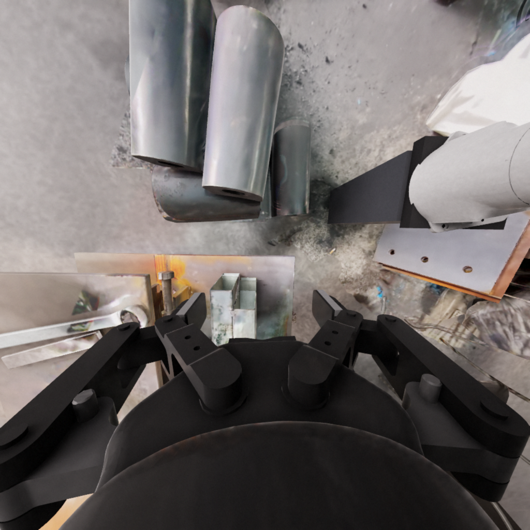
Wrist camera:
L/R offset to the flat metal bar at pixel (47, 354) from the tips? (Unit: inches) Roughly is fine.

12 inches left

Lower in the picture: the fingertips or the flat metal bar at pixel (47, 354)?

the flat metal bar at pixel (47, 354)

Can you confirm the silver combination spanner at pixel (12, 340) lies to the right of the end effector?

no

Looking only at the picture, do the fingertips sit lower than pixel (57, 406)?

no

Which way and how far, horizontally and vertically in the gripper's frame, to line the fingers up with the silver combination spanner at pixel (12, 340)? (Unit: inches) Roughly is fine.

13 inches left, 4 inches down

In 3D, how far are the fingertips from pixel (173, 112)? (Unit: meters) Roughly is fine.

about 0.42 meters

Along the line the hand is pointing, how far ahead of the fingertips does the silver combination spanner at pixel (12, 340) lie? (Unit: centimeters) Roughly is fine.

about 10 centimeters

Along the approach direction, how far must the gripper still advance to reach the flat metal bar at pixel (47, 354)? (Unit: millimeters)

about 95 millimeters

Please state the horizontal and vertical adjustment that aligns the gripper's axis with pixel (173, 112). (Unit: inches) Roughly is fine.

6 inches left, 11 inches up

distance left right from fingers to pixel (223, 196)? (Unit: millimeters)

93 millimeters left

